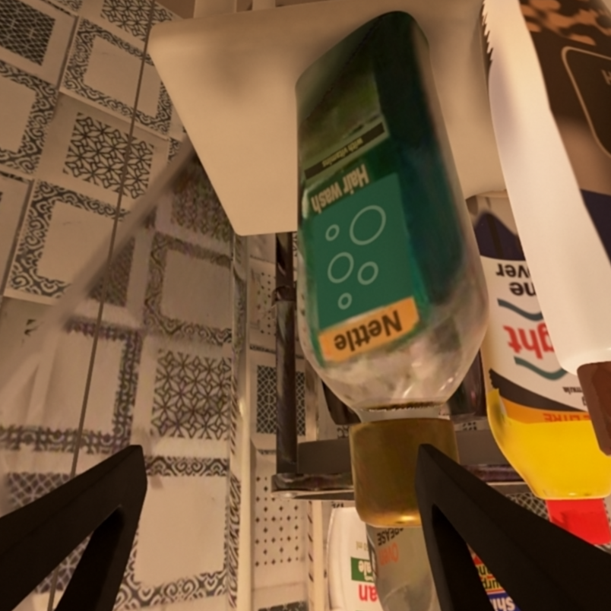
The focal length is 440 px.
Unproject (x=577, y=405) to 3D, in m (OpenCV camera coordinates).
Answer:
(0.178, 0.065, 0.284)

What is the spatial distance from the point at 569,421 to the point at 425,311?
0.191m

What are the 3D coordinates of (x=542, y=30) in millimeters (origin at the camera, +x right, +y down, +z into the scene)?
(103, -120, 188)

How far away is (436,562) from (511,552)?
3.9cm

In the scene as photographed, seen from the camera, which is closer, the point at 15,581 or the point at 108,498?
the point at 15,581

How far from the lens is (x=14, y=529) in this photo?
7.0 cm

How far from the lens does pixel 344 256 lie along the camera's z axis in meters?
0.187

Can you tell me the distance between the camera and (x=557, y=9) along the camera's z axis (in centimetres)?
19.3

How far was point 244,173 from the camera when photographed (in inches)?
13.02

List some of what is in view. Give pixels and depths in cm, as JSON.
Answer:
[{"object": "green bottle", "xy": [359, 179], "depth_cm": 19.5}, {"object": "grey corner shelf rack", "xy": [332, 457], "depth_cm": 46.8}, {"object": "cream pipe", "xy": [317, 516], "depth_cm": 54.9}]

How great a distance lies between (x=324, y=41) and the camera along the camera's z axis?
0.236 metres

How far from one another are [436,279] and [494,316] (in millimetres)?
189

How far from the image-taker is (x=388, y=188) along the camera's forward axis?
18.3cm

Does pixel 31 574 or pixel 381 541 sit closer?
pixel 31 574

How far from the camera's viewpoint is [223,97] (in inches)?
10.53

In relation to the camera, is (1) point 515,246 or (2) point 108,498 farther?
(1) point 515,246

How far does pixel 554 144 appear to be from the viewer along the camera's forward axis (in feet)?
0.536

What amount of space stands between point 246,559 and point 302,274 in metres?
0.411
